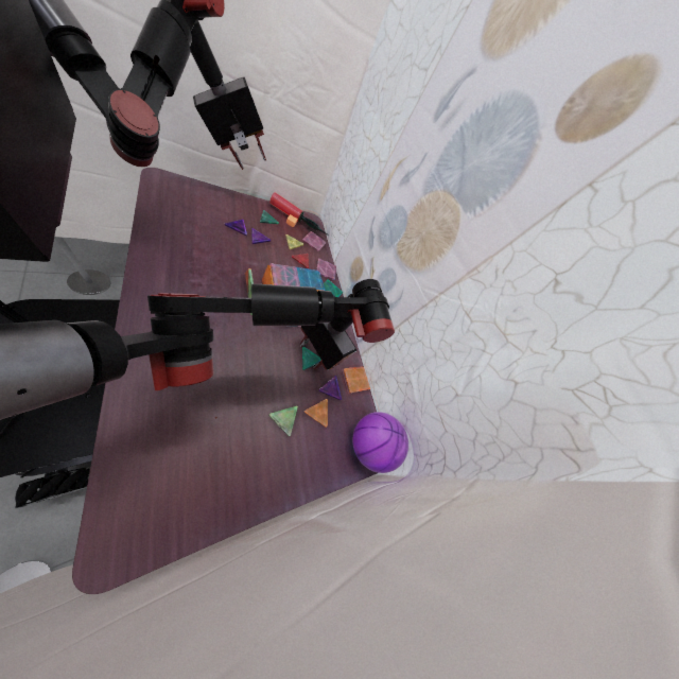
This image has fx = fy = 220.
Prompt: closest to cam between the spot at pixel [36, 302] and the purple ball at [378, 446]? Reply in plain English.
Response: The purple ball at [378, 446] is in front.

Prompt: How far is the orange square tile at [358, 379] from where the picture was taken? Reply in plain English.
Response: Roughly 663 mm.

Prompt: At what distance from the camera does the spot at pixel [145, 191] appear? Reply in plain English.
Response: Looks like 627 mm.

